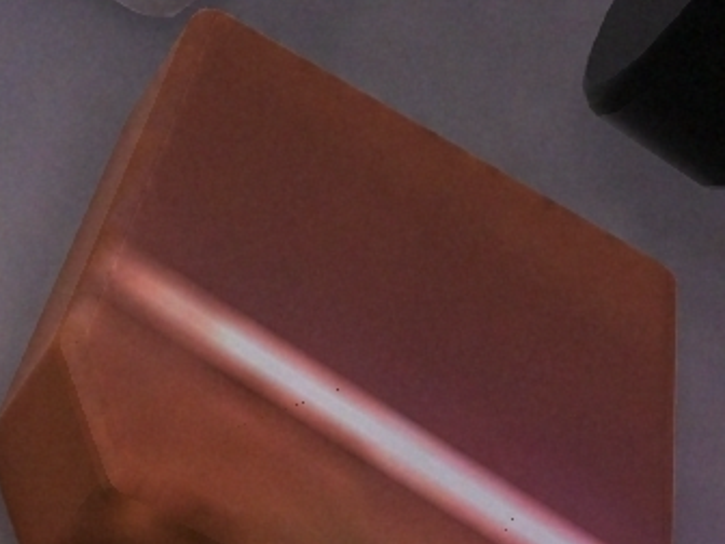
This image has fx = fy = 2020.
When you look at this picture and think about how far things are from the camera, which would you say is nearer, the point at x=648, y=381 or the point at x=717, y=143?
point at x=648, y=381
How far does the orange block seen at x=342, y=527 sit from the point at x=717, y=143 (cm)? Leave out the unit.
12.7
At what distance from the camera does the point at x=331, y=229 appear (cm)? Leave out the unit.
28.8
